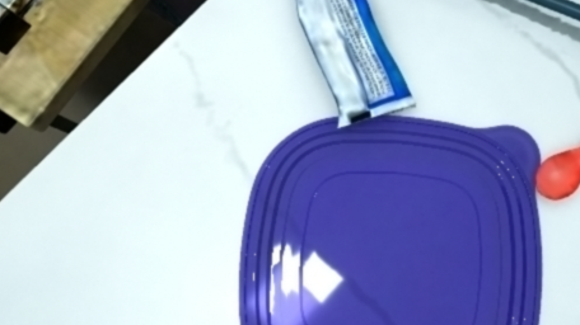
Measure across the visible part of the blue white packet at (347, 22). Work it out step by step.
Physical size ≈ 4.4 cm
Opposite edges: (308, 41), (371, 12)
Size in the image = √((371 − 308)² + (41 − 12)²) = 69 px
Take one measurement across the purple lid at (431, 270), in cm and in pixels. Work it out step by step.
Physical size ≈ 17.0 cm
Opposite edges: (239, 270), (541, 270)
Size in the image = 541 − 239 = 302 px
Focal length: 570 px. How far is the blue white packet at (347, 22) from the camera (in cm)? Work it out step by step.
Distance = focal length × physical size ÷ size in the image = 570 × 4.4 ÷ 69 = 36.3 cm
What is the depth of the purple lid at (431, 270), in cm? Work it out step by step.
Distance = focal length × physical size ÷ size in the image = 570 × 17.0 ÷ 302 = 32.1 cm
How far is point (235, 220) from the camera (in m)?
0.339
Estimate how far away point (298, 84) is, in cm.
35.8
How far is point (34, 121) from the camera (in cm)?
54.9
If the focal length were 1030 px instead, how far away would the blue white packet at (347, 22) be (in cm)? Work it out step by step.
Distance = focal length × physical size ÷ size in the image = 1030 × 4.4 ÷ 69 = 65.7 cm
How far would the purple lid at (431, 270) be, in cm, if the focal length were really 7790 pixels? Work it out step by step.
Distance = focal length × physical size ÷ size in the image = 7790 × 17.0 ÷ 302 = 438.5 cm
